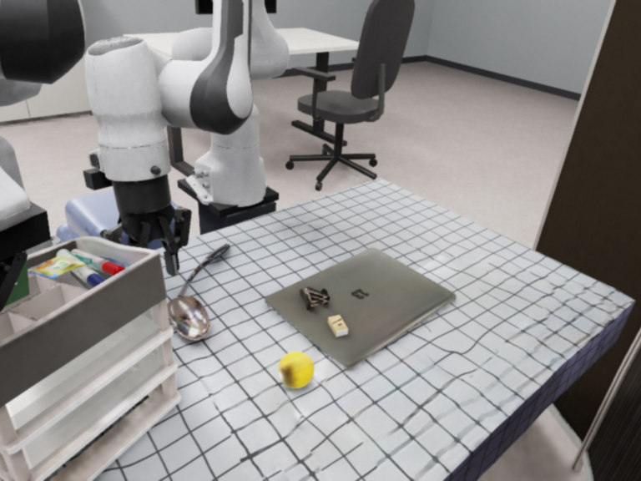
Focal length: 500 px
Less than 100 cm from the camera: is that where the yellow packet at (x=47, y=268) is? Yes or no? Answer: yes
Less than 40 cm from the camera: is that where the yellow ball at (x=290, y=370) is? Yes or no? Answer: no
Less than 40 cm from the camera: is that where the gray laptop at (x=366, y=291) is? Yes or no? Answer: no
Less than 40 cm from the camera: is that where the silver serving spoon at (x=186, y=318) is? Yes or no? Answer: no
